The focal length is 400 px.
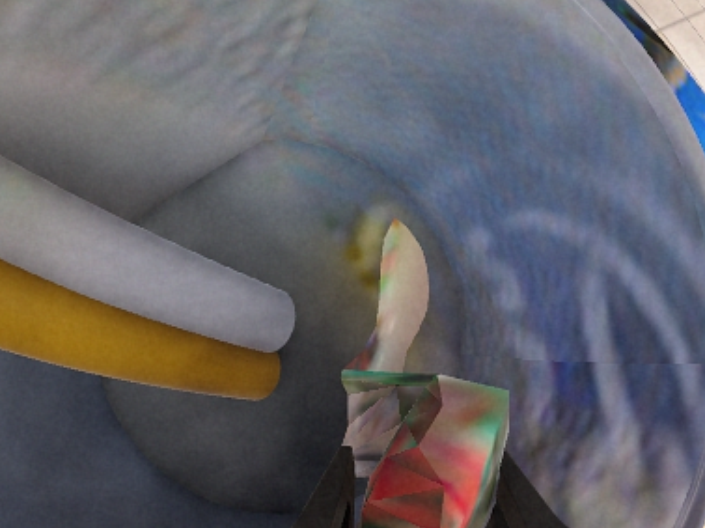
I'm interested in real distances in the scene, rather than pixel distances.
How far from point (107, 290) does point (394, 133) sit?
0.163 metres

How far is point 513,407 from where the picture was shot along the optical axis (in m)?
0.172

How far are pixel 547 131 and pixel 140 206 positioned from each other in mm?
212

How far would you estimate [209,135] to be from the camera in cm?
19.4

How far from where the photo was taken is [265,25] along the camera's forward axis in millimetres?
143

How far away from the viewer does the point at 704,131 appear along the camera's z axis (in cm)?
27.5

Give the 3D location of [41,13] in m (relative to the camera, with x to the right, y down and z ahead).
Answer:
(-0.090, -0.068, 0.073)

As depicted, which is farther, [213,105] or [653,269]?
[213,105]

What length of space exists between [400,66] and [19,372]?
0.228 metres

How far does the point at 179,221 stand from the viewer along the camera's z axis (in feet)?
0.727

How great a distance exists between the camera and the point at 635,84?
10.3 cm

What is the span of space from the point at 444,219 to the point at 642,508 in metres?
0.179

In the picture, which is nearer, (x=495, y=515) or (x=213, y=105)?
(x=495, y=515)

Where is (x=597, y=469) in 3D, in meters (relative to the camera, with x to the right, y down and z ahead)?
(0.089, 0.078, 0.114)

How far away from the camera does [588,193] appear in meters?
0.138

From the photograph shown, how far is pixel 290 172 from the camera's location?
0.771 feet

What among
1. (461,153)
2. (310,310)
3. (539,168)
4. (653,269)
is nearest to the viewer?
(653,269)
